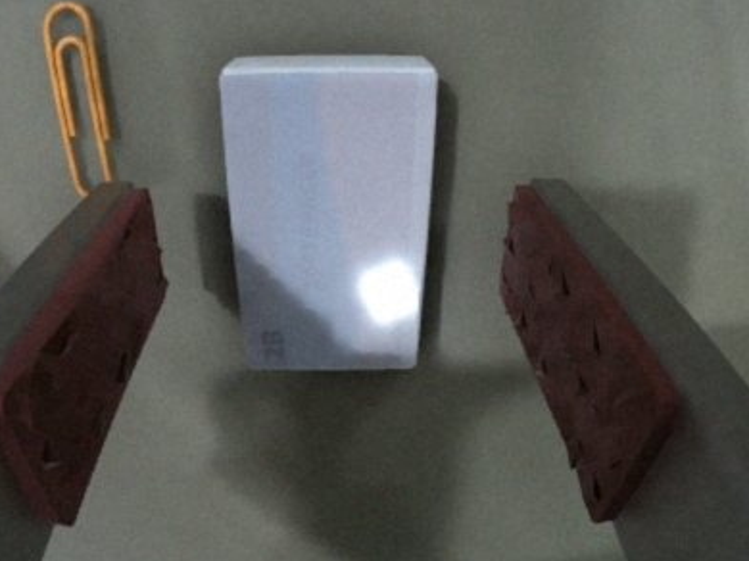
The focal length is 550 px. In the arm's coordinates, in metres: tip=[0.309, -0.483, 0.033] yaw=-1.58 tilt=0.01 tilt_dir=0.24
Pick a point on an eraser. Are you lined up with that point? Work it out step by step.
Eraser: at (348, 160)
Where the gripper would land: (332, 220)
Gap right in the picture: about 0.002 m
Gap up in the picture: about 0.009 m
Picture right, in the arm's axes = (cos(yaw), sin(yaw)) = (cos(-1.58), sin(-1.58)) = (-0.009, -1.000)
Picture up, in the arm's axes = (-sin(yaw), cos(yaw)) = (1.000, -0.009)
Move = gap right * picture right + gap up * picture up = 0.002 * (-0.009, -1.000) + 0.009 * (1.000, -0.009) = (0.009, -0.002) m
Target = tip + move = (0.309, -0.483) + (0.009, -0.002) = (0.318, -0.485) m
Length of the move = sqrt(0.009^2 + (-0.002)^2) = 0.009 m
Lined up (within 0.02 m)? 0.009 < 0.02, so yes
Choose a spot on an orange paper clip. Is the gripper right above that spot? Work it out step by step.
Orange paper clip: at (98, 127)
Where the gripper would land: (332, 220)
Gap right in the picture: about -0.036 m
Gap up in the picture: about 0.012 m
Picture right, in the arm's axes = (cos(yaw), sin(yaw)) = (cos(-1.58), sin(-1.58)) = (-0.009, -1.000)
Picture up, in the arm's axes = (-sin(yaw), cos(yaw)) = (1.000, -0.009)
Move = gap right * picture right + gap up * picture up = -0.036 * (-0.009, -1.000) + 0.012 * (1.000, -0.009) = (0.012, 0.036) m
Target = tip + move = (0.309, -0.483) + (0.012, 0.036) = (0.321, -0.447) m
Length of the move = sqrt(0.012^2 + 0.036^2) = 0.038 m
Lined up (within 0.02 m)? 0.038 >= 0.02, so no
